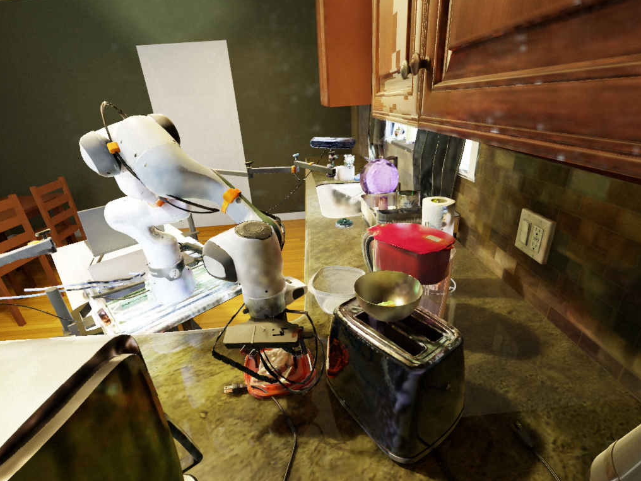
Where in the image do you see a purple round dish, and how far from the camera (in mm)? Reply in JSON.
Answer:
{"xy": [377, 166], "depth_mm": 1503}

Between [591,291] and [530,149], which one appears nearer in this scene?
[530,149]

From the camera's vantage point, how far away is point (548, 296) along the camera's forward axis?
80.3cm

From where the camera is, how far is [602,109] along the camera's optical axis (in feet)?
0.663

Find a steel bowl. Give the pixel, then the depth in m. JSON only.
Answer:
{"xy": [407, 291], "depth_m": 0.599}

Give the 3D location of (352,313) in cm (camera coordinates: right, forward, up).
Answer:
(6.1, 59.9, -14.1)

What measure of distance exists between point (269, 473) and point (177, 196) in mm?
554

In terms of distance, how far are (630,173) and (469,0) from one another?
0.273m

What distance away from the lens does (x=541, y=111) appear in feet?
0.831

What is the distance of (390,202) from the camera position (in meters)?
1.514

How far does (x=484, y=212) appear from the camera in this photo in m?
1.064

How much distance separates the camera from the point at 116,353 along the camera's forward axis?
32.9 centimetres

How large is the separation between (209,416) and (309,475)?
9.15 inches

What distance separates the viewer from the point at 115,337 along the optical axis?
329 millimetres

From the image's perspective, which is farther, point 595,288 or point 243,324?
point 595,288

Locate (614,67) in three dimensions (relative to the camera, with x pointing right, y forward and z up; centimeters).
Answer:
(18.3, 19.3, 10.8)

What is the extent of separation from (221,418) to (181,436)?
20.0cm

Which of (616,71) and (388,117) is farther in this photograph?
(388,117)

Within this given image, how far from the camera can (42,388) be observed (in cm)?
25.7
